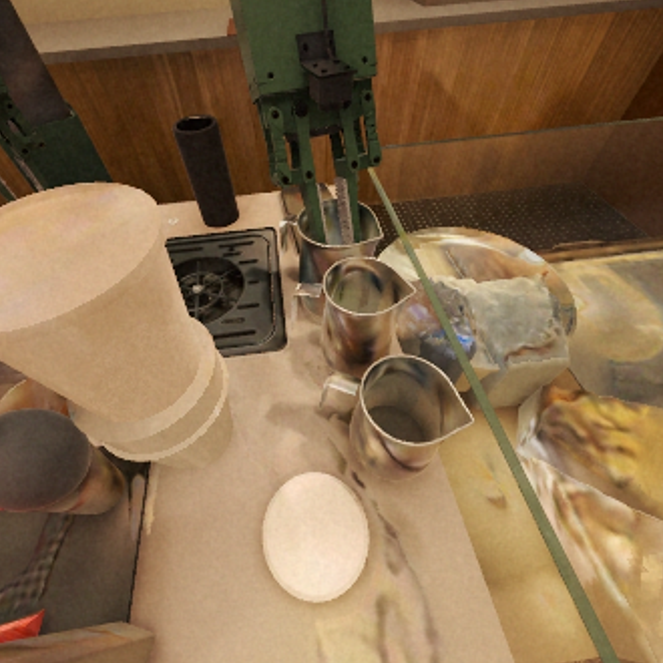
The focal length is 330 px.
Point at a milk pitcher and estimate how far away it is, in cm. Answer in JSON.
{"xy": [390, 394], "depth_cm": 27.5}
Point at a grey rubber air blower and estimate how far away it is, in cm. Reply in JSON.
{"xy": [31, 438], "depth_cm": 16.3}
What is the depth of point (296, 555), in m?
0.216
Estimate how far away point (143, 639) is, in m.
0.184
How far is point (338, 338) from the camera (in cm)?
26.3
